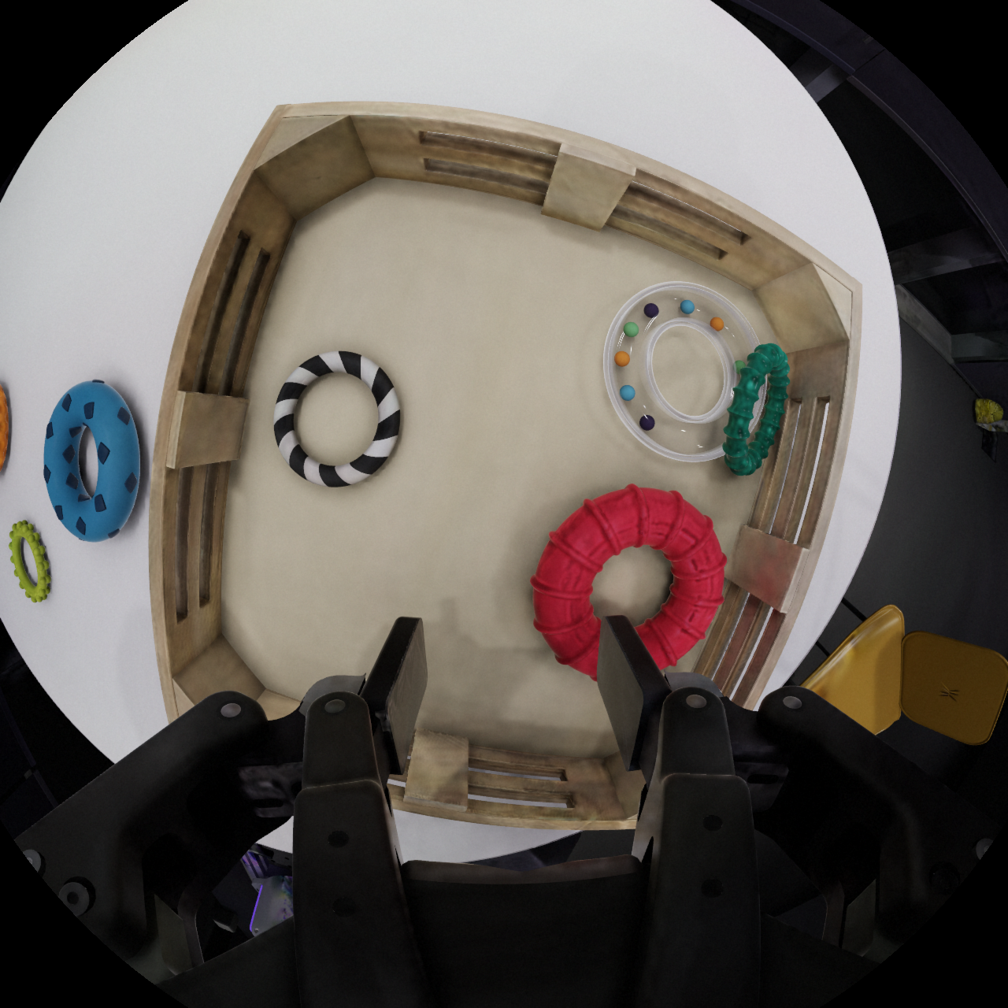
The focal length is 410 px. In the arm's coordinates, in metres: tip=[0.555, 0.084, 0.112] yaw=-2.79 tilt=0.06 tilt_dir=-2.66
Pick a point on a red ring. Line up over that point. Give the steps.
Red ring: at (564, 551)
Where the gripper would land: (499, 568)
Error right in the image ≈ 0.025 m
Error up in the image ≈ 0.015 m
Image right, in the arm's axes = (cos(yaw), sin(yaw)) = (cos(-2.79), sin(-2.79)) = (-0.939, -0.344)
Image up, in the arm's axes = (-sin(yaw), cos(yaw)) = (0.344, -0.939)
Move = error right * image right + error up * image up = 0.025 * (-0.939, -0.344) + 0.015 * (0.344, -0.939) = (-0.018, -0.023) m
Target = tip + move = (0.555, 0.084) + (-0.018, -0.023) = (0.537, 0.061) m
Length of the move = sqrt((-0.018)^2 + (-0.023)^2) = 0.029 m
Lined up before moving (within 0.02 m)? 0.029 >= 0.02, so no
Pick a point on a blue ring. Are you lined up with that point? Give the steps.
Blue ring: at (68, 494)
Where the gripper would land: (499, 568)
Error right in the image ≈ -0.264 m
Error up in the image ≈ 0.042 m
Image right, in the arm's axes = (cos(yaw), sin(yaw)) = (cos(-2.79), sin(-2.79)) = (-0.939, -0.344)
Image up, in the arm's axes = (-sin(yaw), cos(yaw)) = (0.344, -0.939)
Move = error right * image right + error up * image up = -0.264 * (-0.939, -0.344) + 0.042 * (0.344, -0.939) = (0.262, 0.051) m
Target = tip + move = (0.555, 0.084) + (0.262, 0.051) = (0.817, 0.135) m
Length of the move = sqrt(0.262^2 + 0.051^2) = 0.267 m
Lined up (within 0.02 m)? 0.267 >= 0.02, so no
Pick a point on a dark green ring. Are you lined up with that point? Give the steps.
Dark green ring: at (735, 443)
Where the gripper would land: (499, 568)
Error right in the image ≈ 0.096 m
Error up in the image ≈ 0.061 m
Image right, in the arm's axes = (cos(yaw), sin(yaw)) = (cos(-2.79), sin(-2.79)) = (-0.939, -0.344)
Image up, in the arm's axes = (-sin(yaw), cos(yaw)) = (0.344, -0.939)
Move = error right * image right + error up * image up = 0.096 * (-0.939, -0.344) + 0.061 * (0.344, -0.939) = (-0.069, -0.090) m
Target = tip + move = (0.555, 0.084) + (-0.069, -0.090) = (0.486, -0.006) m
Length of the move = sqrt((-0.069)^2 + (-0.090)^2) = 0.113 m
Lined up (within 0.02 m)? 0.113 >= 0.02, so no
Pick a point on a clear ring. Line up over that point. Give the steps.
Clear ring: at (646, 328)
Where the gripper would land: (499, 568)
Error right in the image ≈ 0.060 m
Error up in the image ≈ 0.107 m
Image right, in the arm's axes = (cos(yaw), sin(yaw)) = (cos(-2.79), sin(-2.79)) = (-0.939, -0.344)
Image up, in the arm's axes = (-sin(yaw), cos(yaw)) = (0.344, -0.939)
Move = error right * image right + error up * image up = 0.060 * (-0.939, -0.344) + 0.107 * (0.344, -0.939) = (-0.020, -0.121) m
Target = tip + move = (0.555, 0.084) + (-0.020, -0.121) = (0.535, -0.037) m
Length of the move = sqrt((-0.020)^2 + (-0.121)^2) = 0.123 m
Lined up before moving (within 0.02 m)? 0.123 >= 0.02, so no
